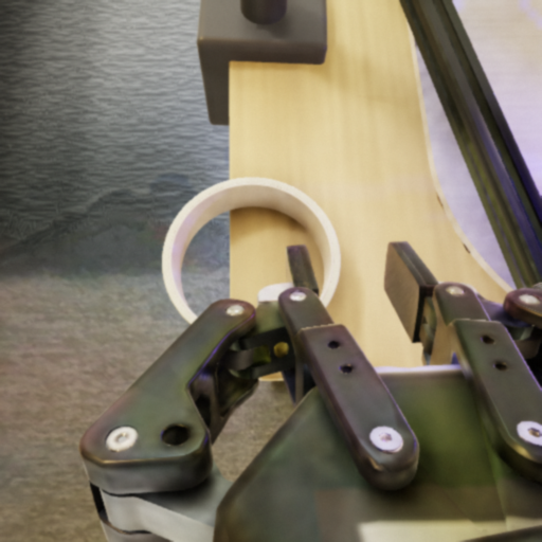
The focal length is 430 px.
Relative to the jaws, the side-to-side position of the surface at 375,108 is 3.8 centimeters to the right.
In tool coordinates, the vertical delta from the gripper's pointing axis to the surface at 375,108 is 4.8 centimeters up.
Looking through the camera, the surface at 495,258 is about 23.1 centimeters away.
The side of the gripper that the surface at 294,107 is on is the left.
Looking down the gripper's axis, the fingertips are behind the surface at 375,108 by 12.5 centimeters.
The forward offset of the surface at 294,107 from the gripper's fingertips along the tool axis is 12.5 centimeters.
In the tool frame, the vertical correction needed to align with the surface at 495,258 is 2.1 centimeters down.
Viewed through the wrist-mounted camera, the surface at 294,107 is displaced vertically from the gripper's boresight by 4.9 centimeters up.
